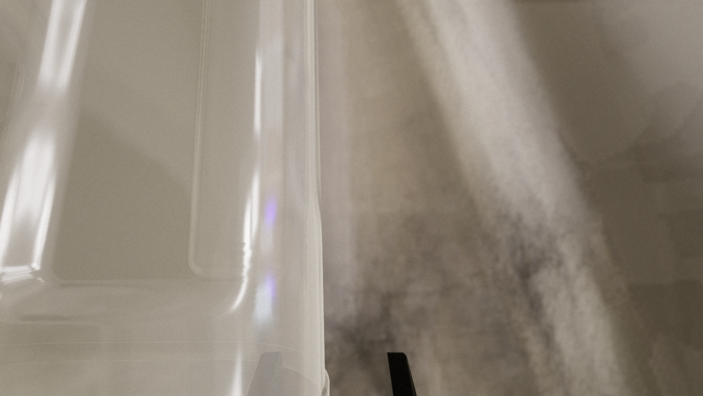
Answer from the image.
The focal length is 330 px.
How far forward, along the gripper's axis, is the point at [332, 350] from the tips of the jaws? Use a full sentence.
The approach depth from the fingertips to the point at [332, 350] is about 2.9 centimetres.
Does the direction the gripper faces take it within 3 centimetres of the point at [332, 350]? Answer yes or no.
Yes
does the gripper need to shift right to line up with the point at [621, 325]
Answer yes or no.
Yes
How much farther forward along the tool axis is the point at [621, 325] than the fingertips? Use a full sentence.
The gripper's remaining advance to be level with the point at [621, 325] is 1.5 centimetres.
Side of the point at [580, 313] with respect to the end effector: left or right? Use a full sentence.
To center on the point at [580, 313], the arm must translate right.
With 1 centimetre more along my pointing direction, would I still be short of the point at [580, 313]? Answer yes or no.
Yes
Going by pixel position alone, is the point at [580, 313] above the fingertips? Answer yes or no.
Yes.
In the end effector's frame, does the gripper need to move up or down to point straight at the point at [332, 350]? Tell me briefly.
It's down.
